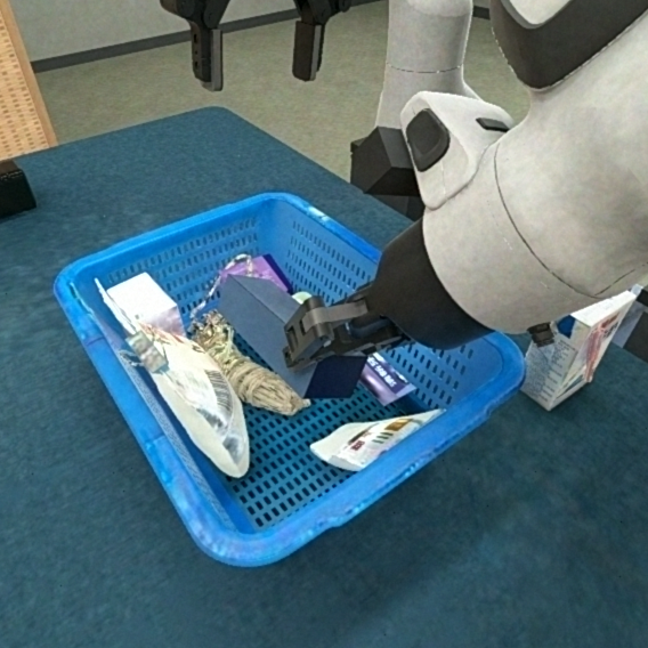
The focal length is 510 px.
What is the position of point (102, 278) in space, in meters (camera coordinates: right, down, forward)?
(-0.217, -0.044, 0.485)

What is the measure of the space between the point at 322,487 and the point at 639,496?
0.25m

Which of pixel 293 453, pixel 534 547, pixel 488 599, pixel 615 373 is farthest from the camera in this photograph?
pixel 615 373

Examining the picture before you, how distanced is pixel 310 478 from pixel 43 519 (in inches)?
8.56

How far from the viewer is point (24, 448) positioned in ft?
1.44

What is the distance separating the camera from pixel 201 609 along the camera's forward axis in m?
0.35

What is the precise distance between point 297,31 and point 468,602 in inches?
16.76

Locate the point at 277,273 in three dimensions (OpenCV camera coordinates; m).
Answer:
(-0.052, -0.055, 0.557)

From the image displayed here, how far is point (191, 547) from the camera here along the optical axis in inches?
15.05

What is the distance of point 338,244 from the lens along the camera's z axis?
1.692ft

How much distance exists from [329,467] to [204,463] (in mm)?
106

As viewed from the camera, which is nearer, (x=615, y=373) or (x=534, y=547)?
(x=534, y=547)

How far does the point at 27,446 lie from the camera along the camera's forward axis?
17.41 inches

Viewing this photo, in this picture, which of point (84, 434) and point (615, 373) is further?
point (615, 373)

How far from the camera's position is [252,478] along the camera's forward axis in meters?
0.43

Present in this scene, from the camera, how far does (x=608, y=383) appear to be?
0.52 meters

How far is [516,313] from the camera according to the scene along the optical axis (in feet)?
0.80
